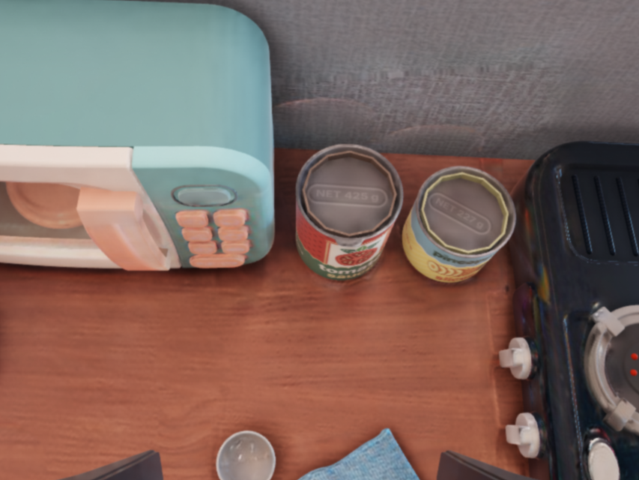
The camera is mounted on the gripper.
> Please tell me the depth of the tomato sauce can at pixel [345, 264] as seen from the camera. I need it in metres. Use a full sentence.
Looking through the camera, the tomato sauce can at pixel [345, 264] is about 0.38 m away.
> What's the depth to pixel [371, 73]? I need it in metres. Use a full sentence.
From where the picture was taken, pixel [371, 73] is about 0.38 m away.
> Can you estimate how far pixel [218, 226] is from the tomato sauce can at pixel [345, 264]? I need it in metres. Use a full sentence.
In the real scene, the tomato sauce can at pixel [345, 264] and pixel [218, 226] are separated by 0.09 m, point to point.
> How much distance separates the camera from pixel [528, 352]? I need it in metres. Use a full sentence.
The camera is separated from pixel [528, 352] by 0.37 m.
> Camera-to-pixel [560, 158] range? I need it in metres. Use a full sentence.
The depth at pixel [560, 158] is 0.41 m.
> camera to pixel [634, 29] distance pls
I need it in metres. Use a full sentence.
In camera coordinates, pixel [634, 29] has a depth of 0.33 m.
